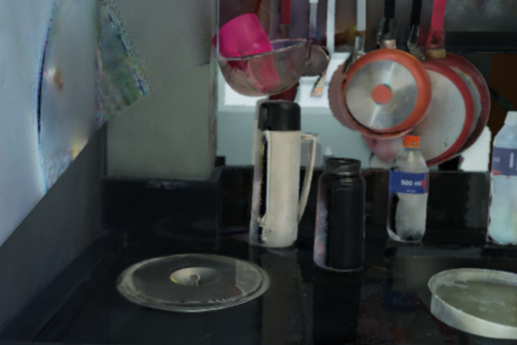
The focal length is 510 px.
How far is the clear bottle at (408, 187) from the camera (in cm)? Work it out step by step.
Actual size: about 17.4 cm
Opposite edges: (406, 242), (410, 147)
Size in the image = sqrt((410 - 406)^2 + (242 - 147)^2) = 95 px
Depth = focal length * actual size / size in the image = 510 * 17.4 / 95 = 93.4 cm
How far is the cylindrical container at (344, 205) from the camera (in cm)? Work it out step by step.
Actual size: about 14.8 cm
Opposite edges: (338, 270), (341, 174)
Size in the image = sqrt((341 - 338)^2 + (270 - 174)^2) = 96 px
Depth = focal length * actual size / size in the image = 510 * 14.8 / 96 = 78.6 cm
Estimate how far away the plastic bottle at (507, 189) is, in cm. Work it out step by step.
Actual size: about 22.2 cm
Opposite edges: (503, 243), (513, 123)
Size in the image = sqrt((513 - 503)^2 + (243 - 123)^2) = 120 px
Depth = focal length * actual size / size in the image = 510 * 22.2 / 120 = 94.3 cm
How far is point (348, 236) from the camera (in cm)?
78.7
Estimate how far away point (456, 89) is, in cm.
95.0
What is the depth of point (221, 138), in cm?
104.1
